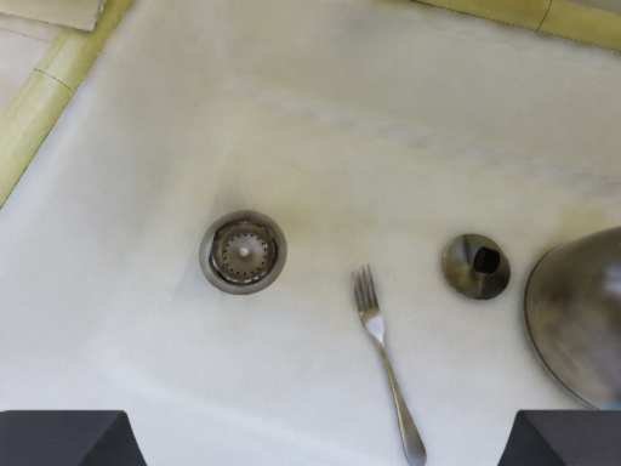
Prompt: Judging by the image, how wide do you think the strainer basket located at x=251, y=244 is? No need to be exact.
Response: Roughly 8 cm.

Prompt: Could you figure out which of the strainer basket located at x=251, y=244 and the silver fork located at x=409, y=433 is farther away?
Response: I think the strainer basket.

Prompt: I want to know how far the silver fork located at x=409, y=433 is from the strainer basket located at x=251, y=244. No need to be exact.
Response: I'd say 27 cm.

